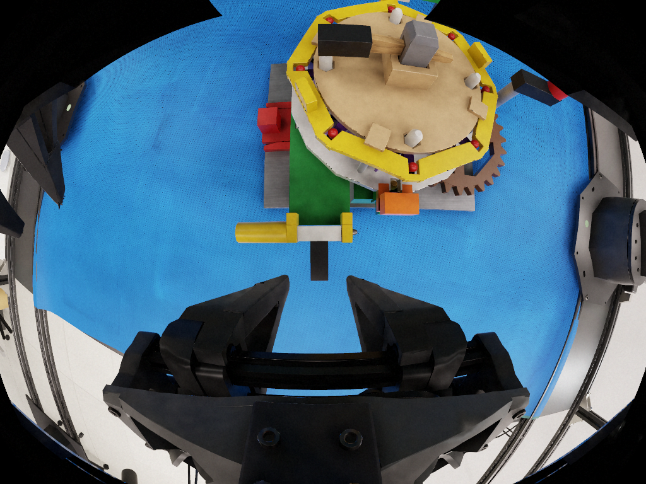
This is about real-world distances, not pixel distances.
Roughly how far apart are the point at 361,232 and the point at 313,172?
91 mm

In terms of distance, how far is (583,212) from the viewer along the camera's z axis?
0.23 m

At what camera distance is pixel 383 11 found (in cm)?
13.4

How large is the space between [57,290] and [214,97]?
38.4 cm

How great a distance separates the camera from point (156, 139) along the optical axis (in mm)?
246

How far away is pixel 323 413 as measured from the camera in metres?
0.05

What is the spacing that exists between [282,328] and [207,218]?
139 mm

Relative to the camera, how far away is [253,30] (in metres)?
0.24

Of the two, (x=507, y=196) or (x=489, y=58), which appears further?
(x=507, y=196)

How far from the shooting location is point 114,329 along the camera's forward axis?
0.841ft

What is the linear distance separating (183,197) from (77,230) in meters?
0.20

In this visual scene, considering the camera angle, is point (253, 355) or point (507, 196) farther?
point (507, 196)

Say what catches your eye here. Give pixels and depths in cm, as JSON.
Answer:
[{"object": "crank", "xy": [520, 80], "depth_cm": 11.2}, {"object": "black-headed wooden peg", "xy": [332, 45], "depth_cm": 10.6}, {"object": "yellow-handled pin", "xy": [270, 231], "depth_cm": 17.1}, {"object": "ring", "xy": [482, 130], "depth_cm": 13.8}]

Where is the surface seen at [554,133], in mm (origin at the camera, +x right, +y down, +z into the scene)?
(338, -158, 248)

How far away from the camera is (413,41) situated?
97 mm

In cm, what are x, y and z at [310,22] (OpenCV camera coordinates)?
(-1.5, -27.3, 24.1)

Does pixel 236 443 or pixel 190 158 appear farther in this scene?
pixel 190 158

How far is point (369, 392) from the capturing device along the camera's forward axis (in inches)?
2.75
